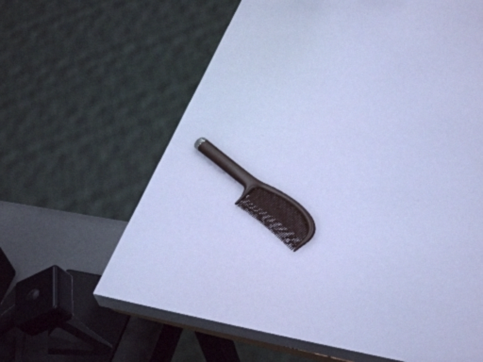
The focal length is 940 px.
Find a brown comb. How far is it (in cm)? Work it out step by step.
Pixel: (252, 191)
Endpoints: (239, 207), (261, 181)
Apparent span = √((261 - 239)² + (207 - 181)²) = 34 px
True span ≈ 4.3 cm
Distance = focal length × true span / apparent span = 940 × 4.3 / 34 = 118.9 cm
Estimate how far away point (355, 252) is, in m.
1.080
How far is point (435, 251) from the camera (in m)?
1.063
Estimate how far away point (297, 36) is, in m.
1.322
